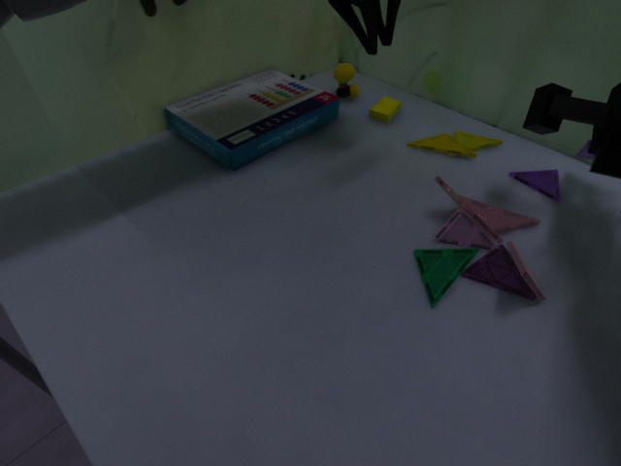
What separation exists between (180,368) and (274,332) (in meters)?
0.081

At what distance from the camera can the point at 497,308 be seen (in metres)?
0.338

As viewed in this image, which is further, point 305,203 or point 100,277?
point 305,203

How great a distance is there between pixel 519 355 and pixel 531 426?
5.8 centimetres

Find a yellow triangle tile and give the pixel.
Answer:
[451,145]

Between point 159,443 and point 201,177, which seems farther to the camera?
point 201,177

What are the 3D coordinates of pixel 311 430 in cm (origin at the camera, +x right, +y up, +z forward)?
(0.1, -14.5, 26.1)

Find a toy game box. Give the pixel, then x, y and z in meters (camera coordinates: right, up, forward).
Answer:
(221,155), at (-0.121, 0.105, 0.485)

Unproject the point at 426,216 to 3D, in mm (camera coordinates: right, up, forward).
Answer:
(140, 19, 428)

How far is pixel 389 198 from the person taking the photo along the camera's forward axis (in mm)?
451

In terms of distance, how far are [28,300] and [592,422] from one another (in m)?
0.490

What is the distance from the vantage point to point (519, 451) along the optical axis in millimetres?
254

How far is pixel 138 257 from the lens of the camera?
1.227ft

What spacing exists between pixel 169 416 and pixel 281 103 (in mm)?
451

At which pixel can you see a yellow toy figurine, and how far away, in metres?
(348, 71), 0.610 metres

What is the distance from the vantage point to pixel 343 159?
51.1cm

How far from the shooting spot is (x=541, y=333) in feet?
1.051

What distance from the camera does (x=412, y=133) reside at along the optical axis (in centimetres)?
56.7

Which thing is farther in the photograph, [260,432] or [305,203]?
[305,203]

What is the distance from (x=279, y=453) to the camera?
25.0 cm

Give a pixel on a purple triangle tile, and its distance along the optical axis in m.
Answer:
(551,182), 0.474 m
